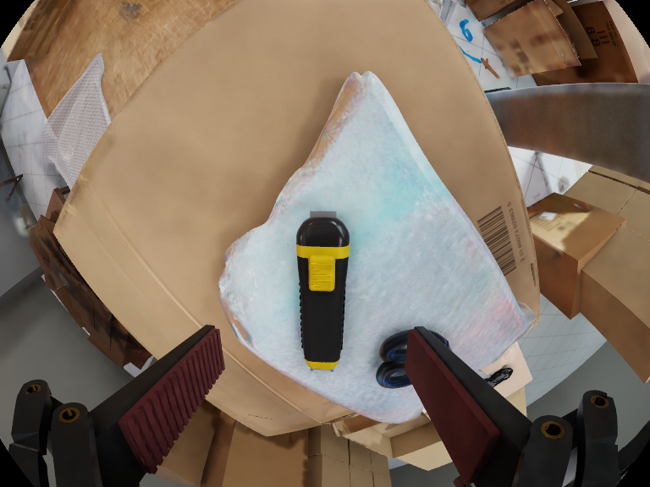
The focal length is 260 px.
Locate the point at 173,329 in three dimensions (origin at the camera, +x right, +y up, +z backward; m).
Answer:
(-0.220, -0.125, -0.324)

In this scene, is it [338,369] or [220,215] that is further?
[220,215]

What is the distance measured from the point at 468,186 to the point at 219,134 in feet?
0.841

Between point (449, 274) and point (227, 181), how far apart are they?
22.1 centimetres

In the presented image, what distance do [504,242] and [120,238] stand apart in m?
0.482

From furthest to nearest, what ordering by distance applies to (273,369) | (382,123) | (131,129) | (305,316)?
(273,369)
(131,129)
(305,316)
(382,123)

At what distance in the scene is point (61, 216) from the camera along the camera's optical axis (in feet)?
0.826

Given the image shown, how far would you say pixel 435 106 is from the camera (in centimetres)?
21.0

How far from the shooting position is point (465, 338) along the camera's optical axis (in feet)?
0.726

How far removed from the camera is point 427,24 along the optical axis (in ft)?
0.575

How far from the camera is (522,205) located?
245 mm

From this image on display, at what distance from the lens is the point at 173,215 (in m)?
0.255

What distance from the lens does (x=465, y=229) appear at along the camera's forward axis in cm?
18.4

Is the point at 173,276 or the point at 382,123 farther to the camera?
the point at 173,276

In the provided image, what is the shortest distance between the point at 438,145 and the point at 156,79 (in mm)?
298

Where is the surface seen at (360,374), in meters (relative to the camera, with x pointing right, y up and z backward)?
(0.036, -0.130, -0.235)

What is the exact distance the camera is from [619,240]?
733 mm
